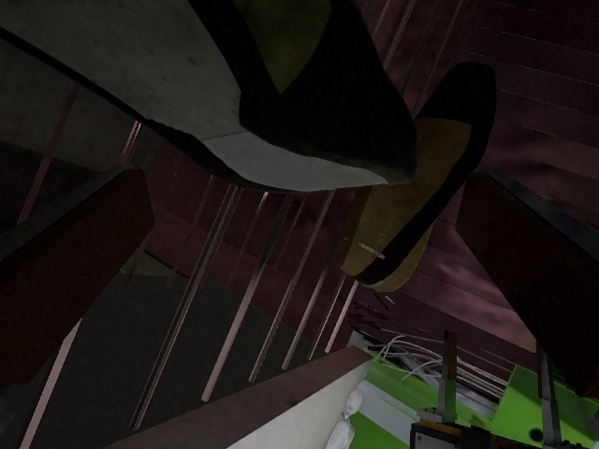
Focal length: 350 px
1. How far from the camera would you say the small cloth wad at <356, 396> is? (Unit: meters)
0.423 m
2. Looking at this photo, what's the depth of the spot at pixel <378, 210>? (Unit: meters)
0.346 m
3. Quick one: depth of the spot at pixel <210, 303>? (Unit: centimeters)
48.8 cm
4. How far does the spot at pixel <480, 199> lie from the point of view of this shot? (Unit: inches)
2.9 in
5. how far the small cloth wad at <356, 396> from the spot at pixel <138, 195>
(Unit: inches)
16.5 in
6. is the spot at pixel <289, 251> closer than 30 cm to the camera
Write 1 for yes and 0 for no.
0
